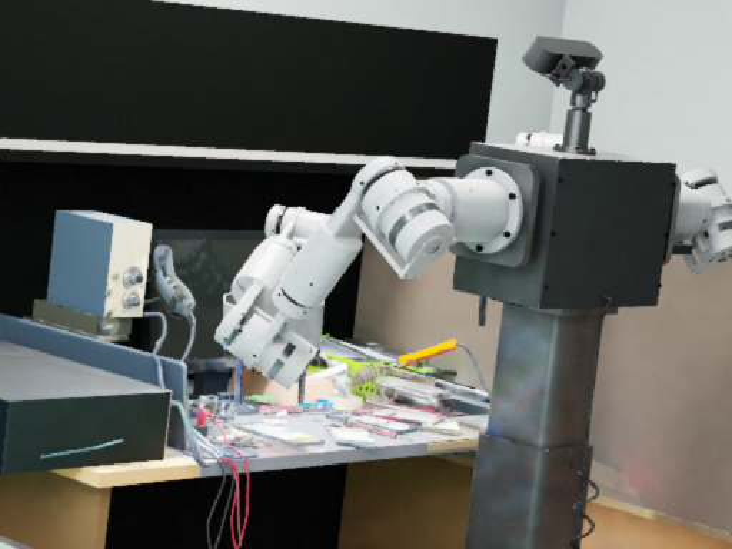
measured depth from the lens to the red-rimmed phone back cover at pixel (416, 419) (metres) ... 4.18
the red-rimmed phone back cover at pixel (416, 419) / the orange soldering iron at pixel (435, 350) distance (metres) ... 0.13
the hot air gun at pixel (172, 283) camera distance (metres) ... 3.86
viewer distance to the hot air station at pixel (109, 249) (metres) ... 3.80
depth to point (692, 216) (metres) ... 3.81
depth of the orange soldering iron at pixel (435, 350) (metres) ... 4.22
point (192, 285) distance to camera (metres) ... 4.03
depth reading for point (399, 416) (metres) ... 4.19
